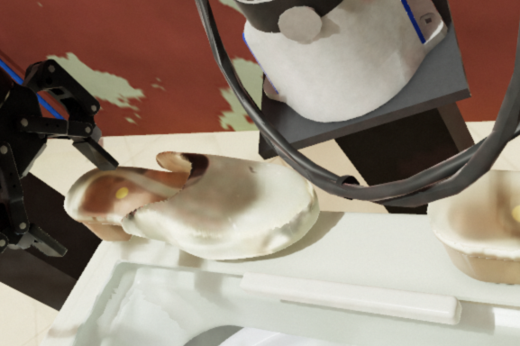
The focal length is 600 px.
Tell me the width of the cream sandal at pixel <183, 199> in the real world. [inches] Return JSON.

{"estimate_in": 3.5}

